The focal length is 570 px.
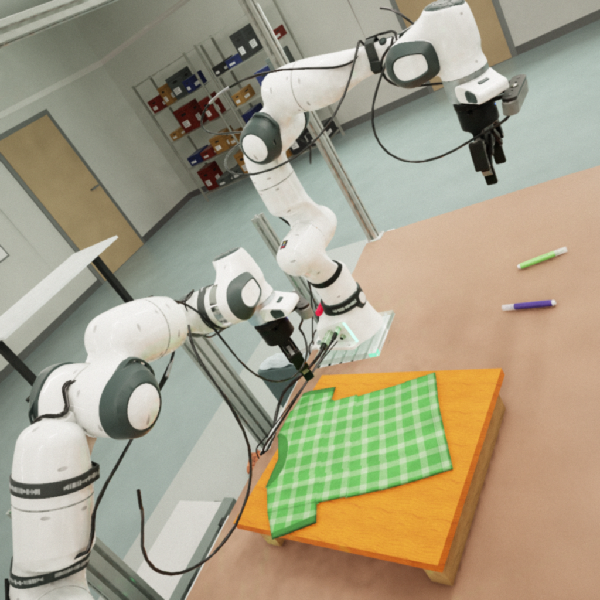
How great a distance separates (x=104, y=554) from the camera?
4.465 ft

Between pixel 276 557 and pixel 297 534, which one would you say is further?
pixel 276 557

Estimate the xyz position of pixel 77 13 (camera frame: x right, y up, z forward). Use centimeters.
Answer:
(-50.5, 65.2, 128.7)

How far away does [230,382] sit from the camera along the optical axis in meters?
1.792

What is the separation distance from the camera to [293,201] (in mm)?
1468

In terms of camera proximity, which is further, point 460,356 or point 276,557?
point 460,356

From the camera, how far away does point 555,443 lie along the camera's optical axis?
1.085 meters

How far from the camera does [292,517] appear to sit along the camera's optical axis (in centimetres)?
113.0

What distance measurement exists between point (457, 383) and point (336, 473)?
31.8cm

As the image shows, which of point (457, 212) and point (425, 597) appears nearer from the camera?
point (425, 597)

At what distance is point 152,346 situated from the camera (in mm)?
924

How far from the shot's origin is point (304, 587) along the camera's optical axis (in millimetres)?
1114

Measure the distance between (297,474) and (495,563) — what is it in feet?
1.425

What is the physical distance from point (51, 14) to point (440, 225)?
1.388 metres

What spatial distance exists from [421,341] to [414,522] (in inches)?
25.80

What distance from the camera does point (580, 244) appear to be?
154.8 cm

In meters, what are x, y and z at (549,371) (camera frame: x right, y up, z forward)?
(0.545, -0.156, 1.239)

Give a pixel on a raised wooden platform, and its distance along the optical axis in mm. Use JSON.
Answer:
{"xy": [476, 407], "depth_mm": 1123}
